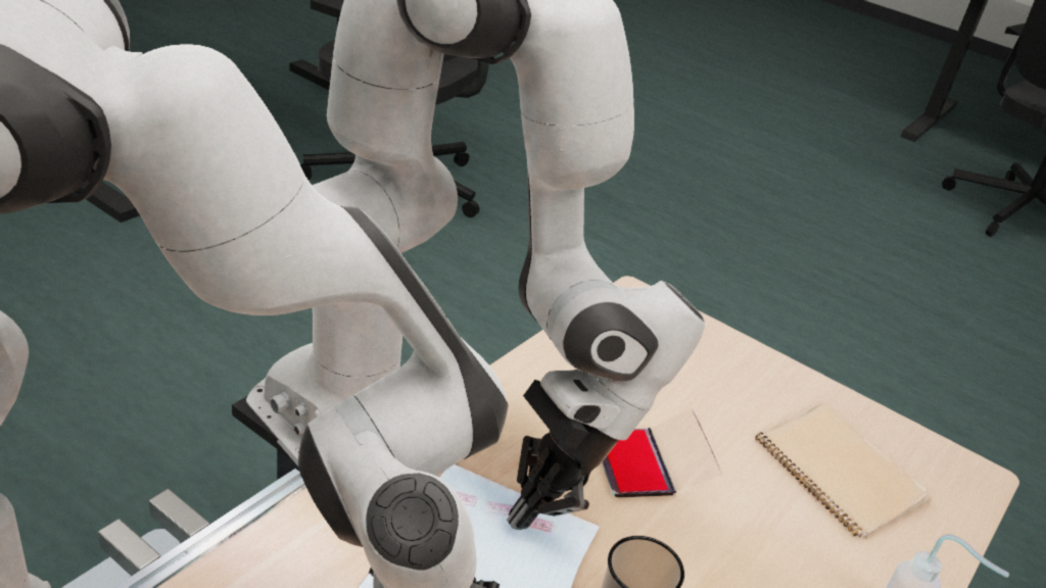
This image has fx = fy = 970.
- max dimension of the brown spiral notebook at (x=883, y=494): 0.21 meters
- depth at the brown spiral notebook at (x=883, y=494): 1.34 meters
